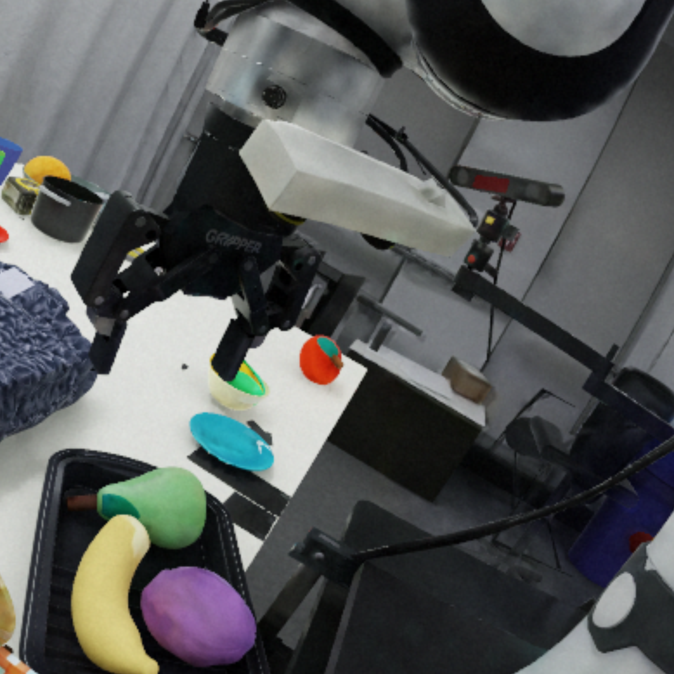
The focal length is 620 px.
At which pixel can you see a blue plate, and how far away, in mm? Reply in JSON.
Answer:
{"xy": [238, 454], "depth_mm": 633}

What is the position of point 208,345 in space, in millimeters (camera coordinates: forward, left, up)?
(887, 187, -14)

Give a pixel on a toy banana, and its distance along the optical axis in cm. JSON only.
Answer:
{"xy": [94, 588], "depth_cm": 32.6}

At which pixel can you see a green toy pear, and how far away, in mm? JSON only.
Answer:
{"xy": [160, 499], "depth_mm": 415}

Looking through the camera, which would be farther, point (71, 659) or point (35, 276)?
point (35, 276)

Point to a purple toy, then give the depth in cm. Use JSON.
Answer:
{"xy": [193, 614], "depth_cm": 32.5}

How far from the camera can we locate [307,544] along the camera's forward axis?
17.84 inches

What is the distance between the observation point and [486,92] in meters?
0.209

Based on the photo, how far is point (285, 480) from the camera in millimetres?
646

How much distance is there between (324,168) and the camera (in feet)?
0.777

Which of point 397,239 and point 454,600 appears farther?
point 454,600

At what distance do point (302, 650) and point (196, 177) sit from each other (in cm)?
31.6

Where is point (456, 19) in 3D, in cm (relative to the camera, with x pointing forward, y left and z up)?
(19.1, -4.3, 10.9)

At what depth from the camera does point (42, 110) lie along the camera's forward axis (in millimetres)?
1779

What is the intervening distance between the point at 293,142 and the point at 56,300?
0.395 metres

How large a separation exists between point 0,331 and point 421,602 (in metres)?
0.384

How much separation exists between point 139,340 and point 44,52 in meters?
1.418

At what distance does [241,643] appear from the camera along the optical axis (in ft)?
1.090

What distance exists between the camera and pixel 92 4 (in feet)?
5.526

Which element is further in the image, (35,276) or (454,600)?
(35,276)

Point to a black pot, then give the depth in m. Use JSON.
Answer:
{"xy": [73, 220], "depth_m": 0.922}

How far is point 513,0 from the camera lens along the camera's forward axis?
0.582 ft
